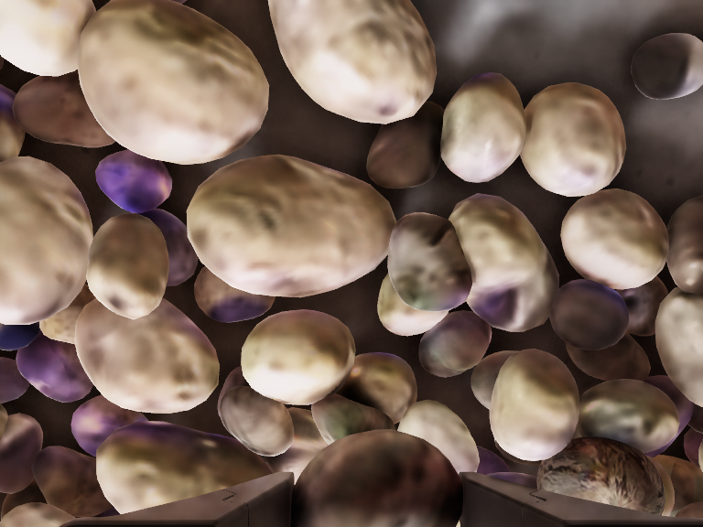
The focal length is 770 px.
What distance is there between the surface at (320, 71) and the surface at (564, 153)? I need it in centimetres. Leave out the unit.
9.5
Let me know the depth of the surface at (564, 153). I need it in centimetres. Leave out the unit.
28.7
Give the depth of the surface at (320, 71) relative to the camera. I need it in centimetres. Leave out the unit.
27.6
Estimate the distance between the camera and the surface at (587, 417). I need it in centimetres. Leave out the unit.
30.9
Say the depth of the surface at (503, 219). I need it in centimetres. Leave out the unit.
29.5
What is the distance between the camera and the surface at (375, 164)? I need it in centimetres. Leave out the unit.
30.7
